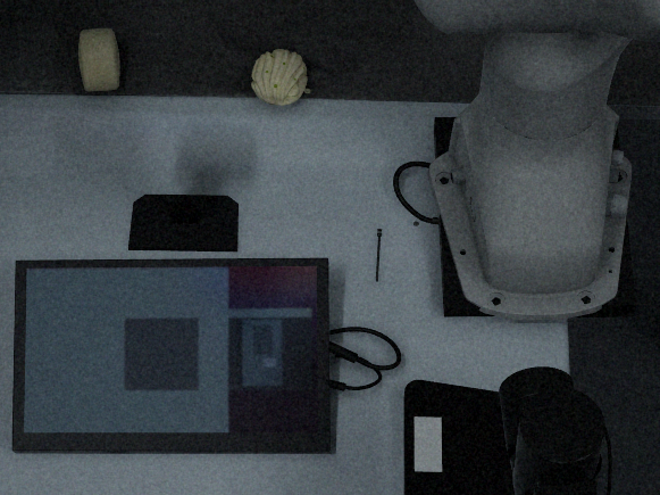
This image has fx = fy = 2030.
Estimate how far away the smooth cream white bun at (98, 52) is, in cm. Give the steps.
Actual size ≈ 6.0 cm
Opposite edges: (97, 28), (100, 90)
Apparent size = √((100 - 97)² + (90 - 28)²) = 62 px
Distance from the camera = focal length · actual size / apparent size = 2030 · 6.0 / 62 = 196.5 cm
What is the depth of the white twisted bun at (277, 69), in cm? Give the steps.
Actual size ≈ 5.5 cm
Opposite edges: (274, 50), (283, 105)
Apparent size = √((283 - 274)² + (105 - 50)²) = 56 px
Distance from the camera = focal length · actual size / apparent size = 2030 · 5.5 / 56 = 199.4 cm
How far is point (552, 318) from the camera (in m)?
1.807
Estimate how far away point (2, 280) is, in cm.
184.6
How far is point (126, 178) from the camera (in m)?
1.905
